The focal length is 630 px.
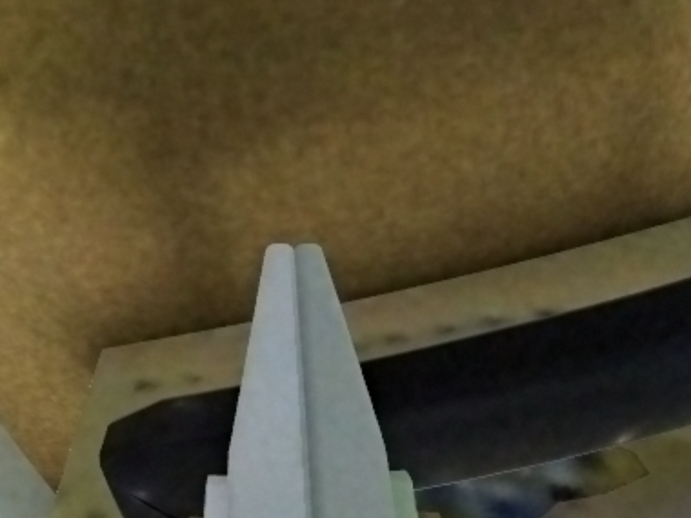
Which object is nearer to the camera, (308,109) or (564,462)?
(564,462)

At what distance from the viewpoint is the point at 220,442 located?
120 millimetres

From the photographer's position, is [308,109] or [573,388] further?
[308,109]

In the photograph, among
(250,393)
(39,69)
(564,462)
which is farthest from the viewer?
(39,69)

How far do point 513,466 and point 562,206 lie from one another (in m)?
0.173

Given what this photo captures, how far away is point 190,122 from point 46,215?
77mm

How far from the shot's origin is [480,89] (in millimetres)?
240

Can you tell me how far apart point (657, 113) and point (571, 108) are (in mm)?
45

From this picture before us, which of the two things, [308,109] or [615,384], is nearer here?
[615,384]

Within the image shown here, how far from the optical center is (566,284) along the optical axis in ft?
0.859

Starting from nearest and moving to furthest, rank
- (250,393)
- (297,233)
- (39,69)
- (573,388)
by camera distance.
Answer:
(250,393) < (573,388) < (39,69) < (297,233)

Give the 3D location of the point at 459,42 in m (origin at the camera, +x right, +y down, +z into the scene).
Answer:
(0.045, -0.081, 0.228)

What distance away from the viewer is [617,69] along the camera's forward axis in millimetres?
242

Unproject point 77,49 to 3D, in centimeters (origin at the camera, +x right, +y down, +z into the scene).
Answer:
(-9.9, -7.8, 21.0)

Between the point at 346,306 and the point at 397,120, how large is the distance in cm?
8.7

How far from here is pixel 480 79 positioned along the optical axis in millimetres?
237

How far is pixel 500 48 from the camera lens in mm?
231

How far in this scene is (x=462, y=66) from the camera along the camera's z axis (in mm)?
234

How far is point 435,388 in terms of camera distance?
0.117 metres

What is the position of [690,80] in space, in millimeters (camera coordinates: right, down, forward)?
(157, -76, 248)

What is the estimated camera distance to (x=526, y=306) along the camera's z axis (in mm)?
257

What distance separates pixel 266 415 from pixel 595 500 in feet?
0.440

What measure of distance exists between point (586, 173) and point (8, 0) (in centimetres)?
24.9
